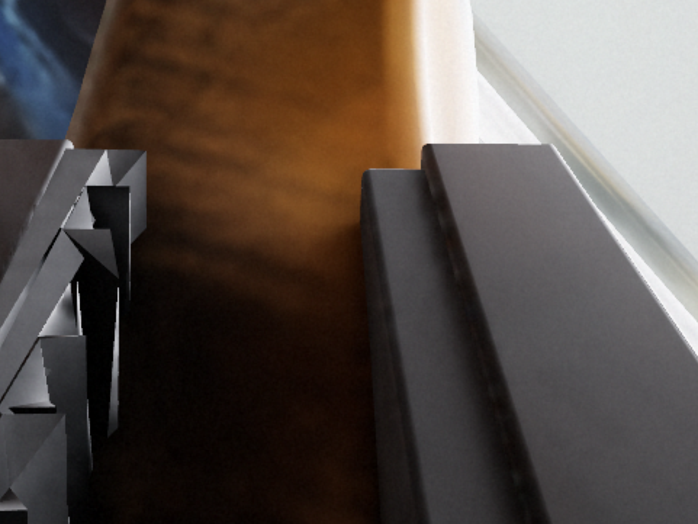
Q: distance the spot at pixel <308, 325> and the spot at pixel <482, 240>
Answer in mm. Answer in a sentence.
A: The straight-line distance between the spot at pixel <308, 325> and the spot at pixel <482, 240> is 10 millimetres.
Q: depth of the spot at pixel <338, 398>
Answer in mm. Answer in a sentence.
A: Looking through the camera, the spot at pixel <338, 398> is about 66 millimetres away.
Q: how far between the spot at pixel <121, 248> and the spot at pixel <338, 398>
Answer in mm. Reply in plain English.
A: Straight-line distance, the spot at pixel <121, 248> to the spot at pixel <338, 398>: 12 millimetres.
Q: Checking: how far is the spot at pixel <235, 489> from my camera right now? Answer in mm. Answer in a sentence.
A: From where the picture was taken, the spot at pixel <235, 489> is about 61 millimetres away.
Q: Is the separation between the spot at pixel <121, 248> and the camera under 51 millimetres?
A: No.
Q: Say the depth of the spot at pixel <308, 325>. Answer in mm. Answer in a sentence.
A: The distance from the camera to the spot at pixel <308, 325> comes out to 70 millimetres.
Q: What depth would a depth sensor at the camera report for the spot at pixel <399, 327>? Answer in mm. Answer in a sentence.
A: The spot at pixel <399, 327> lies at roughly 58 millimetres from the camera.
